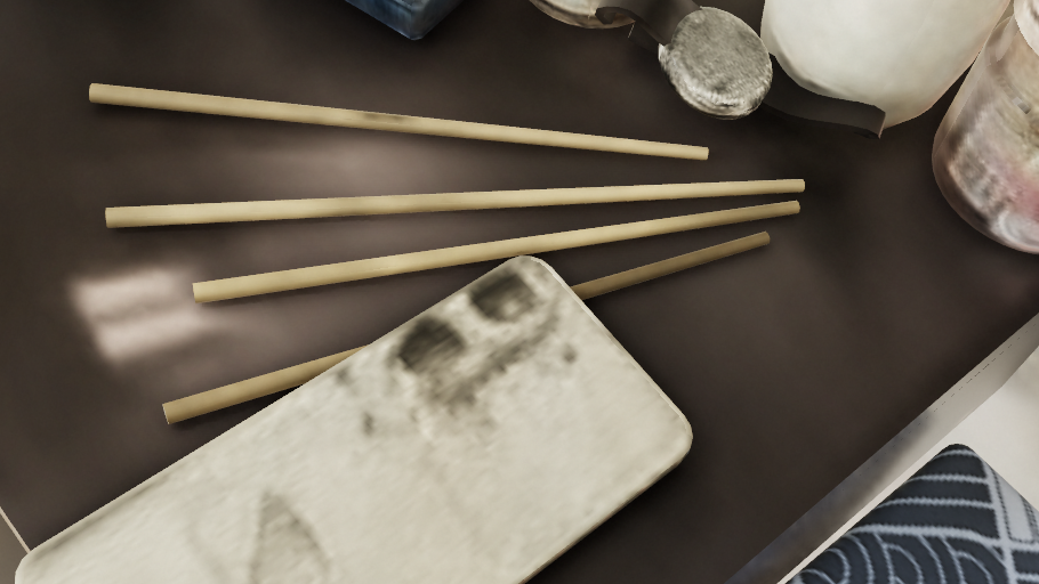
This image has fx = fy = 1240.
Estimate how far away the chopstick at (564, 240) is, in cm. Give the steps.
True span ≈ 19.0 cm
Opposite edges: (194, 293), (800, 207)
Span in the image = √((800 − 194)² + (293 − 207)²) = 612 px
Depth = focal length × true span ÷ span in the image = 1240 × 19.0 ÷ 612 = 38.5 cm
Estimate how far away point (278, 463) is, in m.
0.317
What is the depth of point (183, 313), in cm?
35.4
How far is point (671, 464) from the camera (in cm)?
33.3
